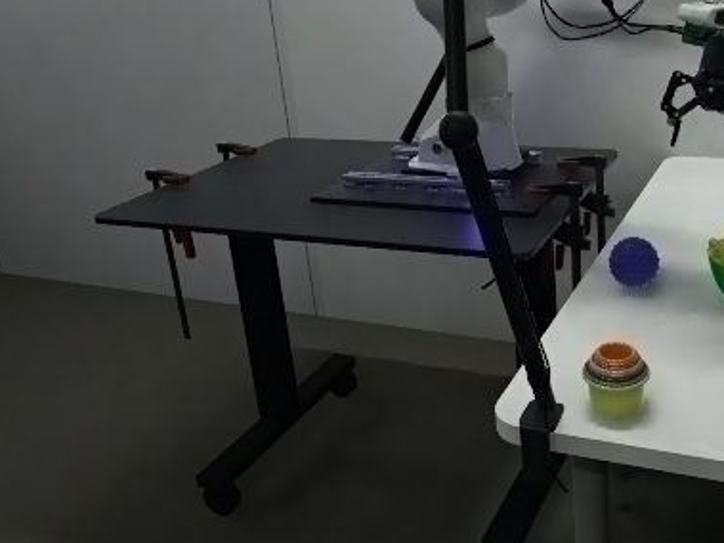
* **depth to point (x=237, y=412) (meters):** 2.32
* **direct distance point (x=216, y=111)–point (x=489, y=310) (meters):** 1.09
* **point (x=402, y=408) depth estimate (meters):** 2.19
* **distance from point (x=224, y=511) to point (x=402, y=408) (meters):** 0.51
